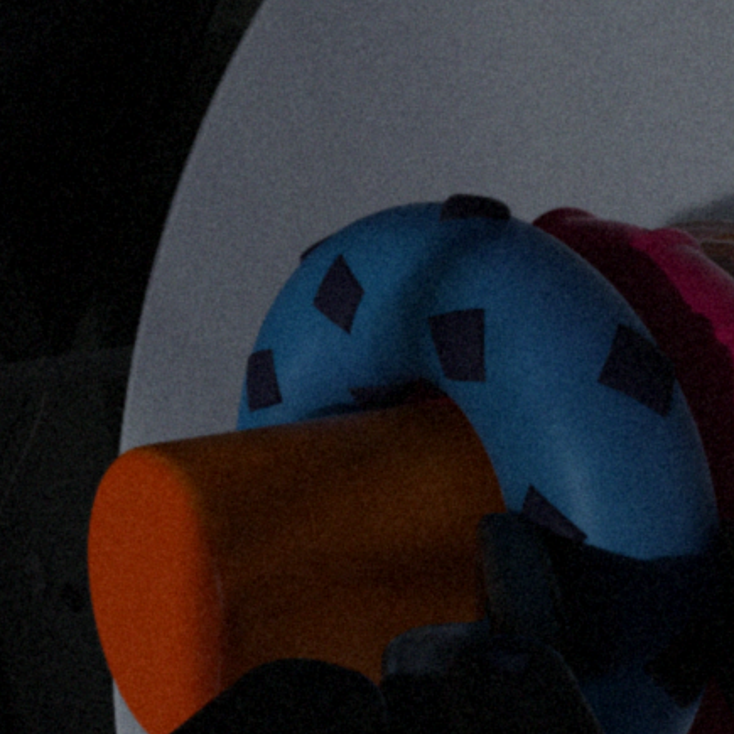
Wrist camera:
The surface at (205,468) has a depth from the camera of 16 cm.
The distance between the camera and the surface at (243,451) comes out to 17 cm.
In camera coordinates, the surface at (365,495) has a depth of 17 cm.
